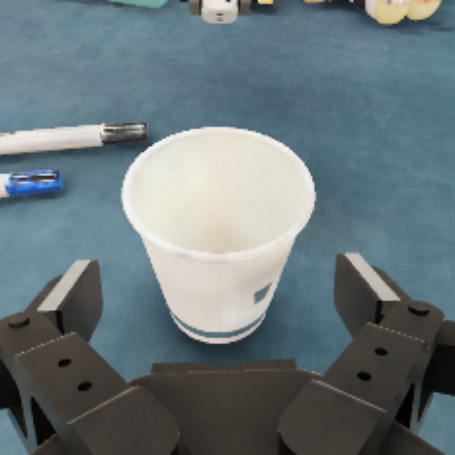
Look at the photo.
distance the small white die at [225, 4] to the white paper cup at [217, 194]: 92 mm
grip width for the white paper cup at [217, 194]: 69 mm
